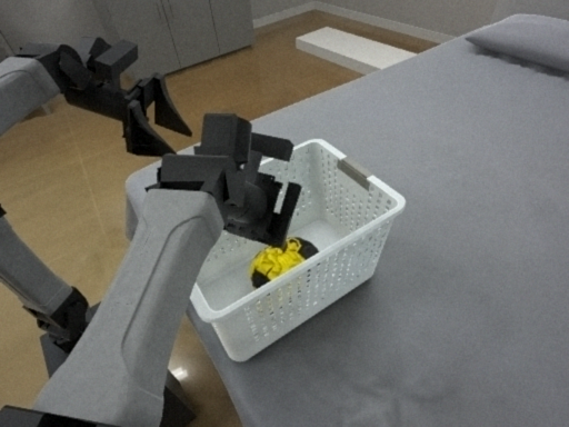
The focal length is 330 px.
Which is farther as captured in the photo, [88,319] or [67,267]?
[67,267]

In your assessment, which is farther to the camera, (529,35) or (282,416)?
(529,35)

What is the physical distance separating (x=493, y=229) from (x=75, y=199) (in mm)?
2000

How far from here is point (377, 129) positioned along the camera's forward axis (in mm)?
1147

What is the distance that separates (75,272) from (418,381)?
1.510m

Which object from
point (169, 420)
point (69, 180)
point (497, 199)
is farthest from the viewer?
point (69, 180)

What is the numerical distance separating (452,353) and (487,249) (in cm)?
28.1

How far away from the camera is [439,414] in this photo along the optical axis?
55.4 centimetres

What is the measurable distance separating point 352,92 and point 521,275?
2.973 ft

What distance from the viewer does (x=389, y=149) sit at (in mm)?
1064

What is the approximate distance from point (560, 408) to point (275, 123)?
1052 millimetres

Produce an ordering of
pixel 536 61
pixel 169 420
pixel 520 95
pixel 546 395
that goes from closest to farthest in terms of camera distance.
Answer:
pixel 546 395, pixel 169 420, pixel 520 95, pixel 536 61

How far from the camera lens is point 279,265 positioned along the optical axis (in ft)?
2.217

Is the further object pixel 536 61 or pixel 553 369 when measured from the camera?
pixel 536 61

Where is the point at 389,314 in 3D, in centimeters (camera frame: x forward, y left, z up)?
(68.2, -21.4, -20.5)

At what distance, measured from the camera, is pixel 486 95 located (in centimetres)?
125.4

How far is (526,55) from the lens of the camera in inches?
53.74

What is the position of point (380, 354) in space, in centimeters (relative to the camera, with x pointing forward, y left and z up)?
(62.8, -18.1, -26.4)

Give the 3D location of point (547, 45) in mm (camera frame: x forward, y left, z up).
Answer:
(1311, -1031, 660)

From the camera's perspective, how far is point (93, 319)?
0.234 meters

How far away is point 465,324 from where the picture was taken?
0.656 metres

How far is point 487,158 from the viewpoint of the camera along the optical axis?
0.999 meters

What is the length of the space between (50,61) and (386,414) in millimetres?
765
